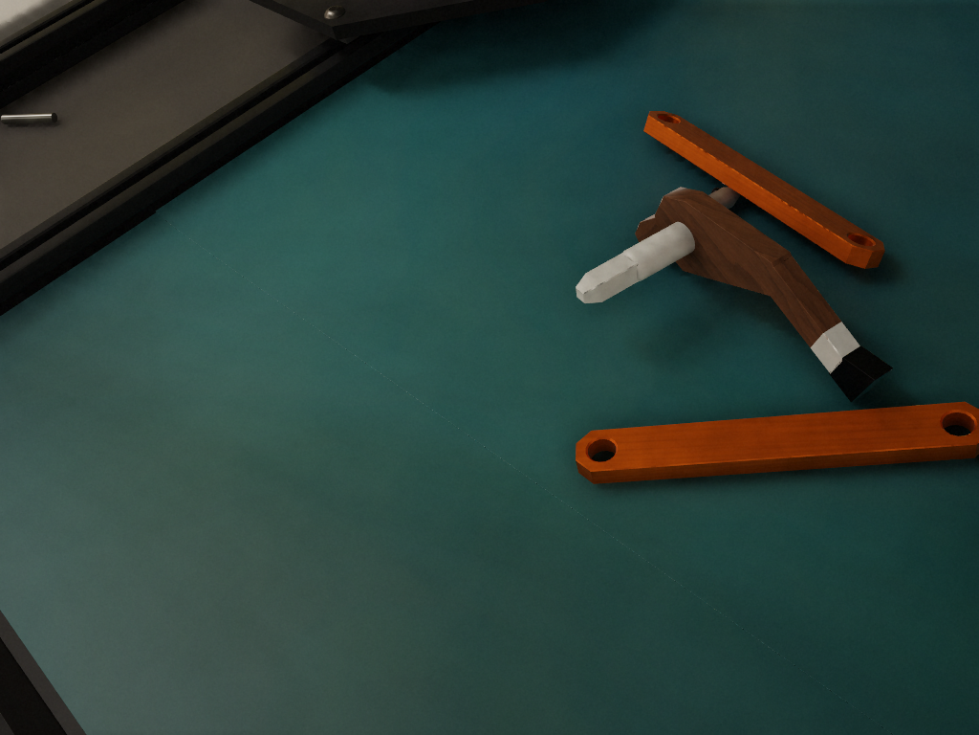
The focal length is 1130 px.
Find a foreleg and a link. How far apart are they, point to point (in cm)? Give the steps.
Foreleg: pixel (735, 260), depth ≈ 31.5 cm
Link: pixel (802, 444), depth ≈ 28.9 cm
Gap across the image ≈ 5.1 cm
Depth gap = 31.5 - 28.9 = 2.6 cm
Total distance = sqrt(gap across the image^2 + depth gap^2) = sqrt(5.1^2 + 2.6^2) = 5.7 cm
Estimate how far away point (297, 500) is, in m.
0.321
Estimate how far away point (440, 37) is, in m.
0.475
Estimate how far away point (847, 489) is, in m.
0.285
